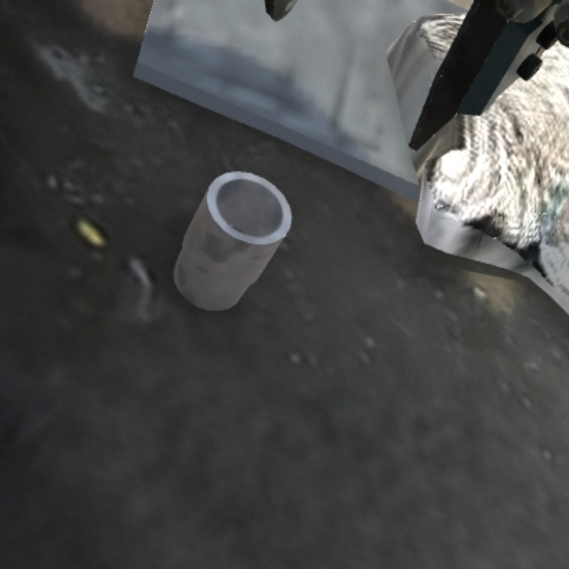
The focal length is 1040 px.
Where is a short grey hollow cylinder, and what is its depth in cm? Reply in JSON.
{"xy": [224, 247], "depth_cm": 30.8}
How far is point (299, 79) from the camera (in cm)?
40.1
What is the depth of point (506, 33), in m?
0.195
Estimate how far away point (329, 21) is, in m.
0.428
